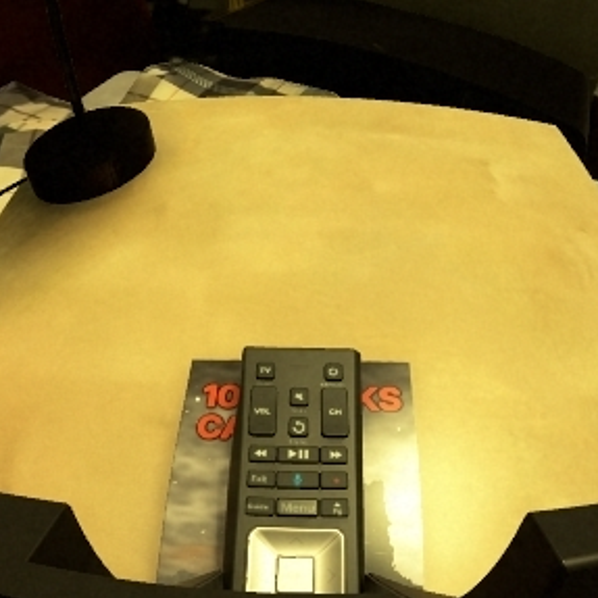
Prompt: Current distance from fingertips to the table lamp near (x=53, y=161)?
Response: The table lamp near (x=53, y=161) is 36 cm away.

